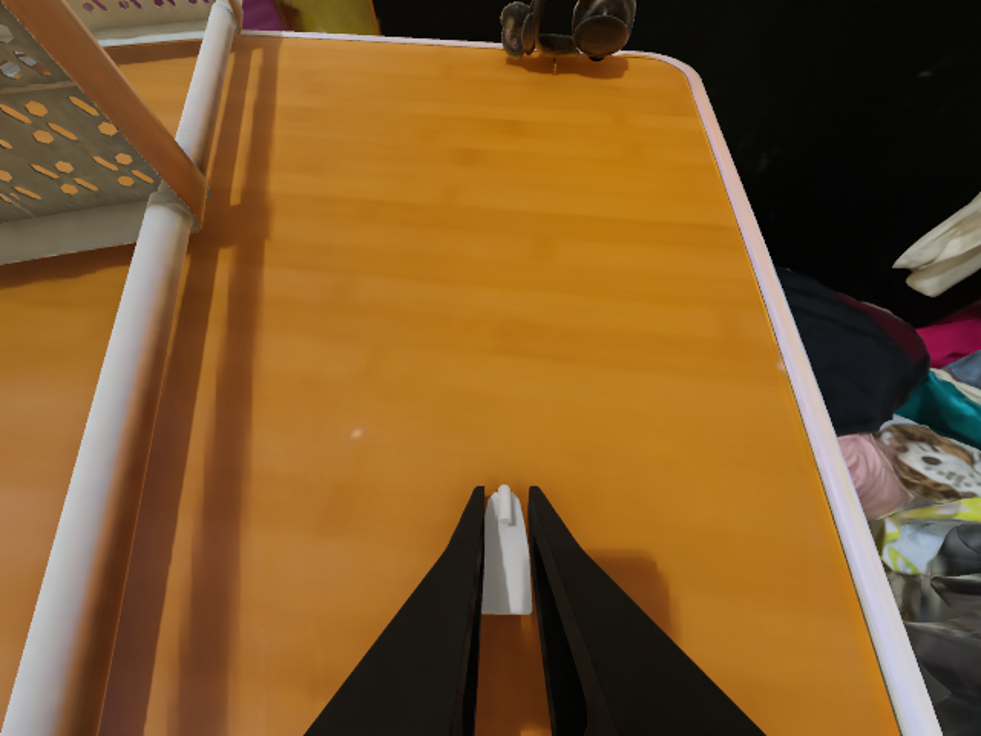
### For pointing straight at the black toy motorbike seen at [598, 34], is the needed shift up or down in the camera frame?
Up.

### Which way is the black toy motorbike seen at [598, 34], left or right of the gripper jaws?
Right.

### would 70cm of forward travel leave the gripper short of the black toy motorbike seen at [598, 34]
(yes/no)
No.

